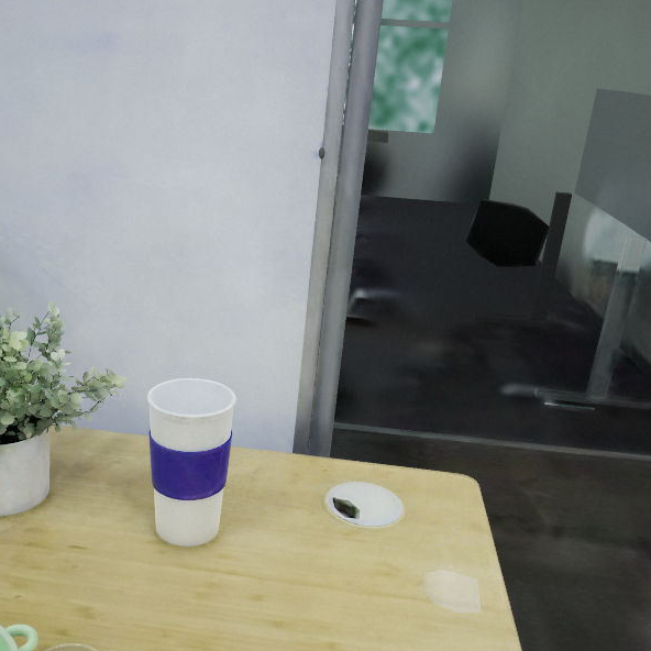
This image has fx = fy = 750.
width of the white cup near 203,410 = 0.079 metres
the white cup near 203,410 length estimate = 0.176 metres
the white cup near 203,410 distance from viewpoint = 0.803 metres
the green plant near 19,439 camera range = 0.793 metres
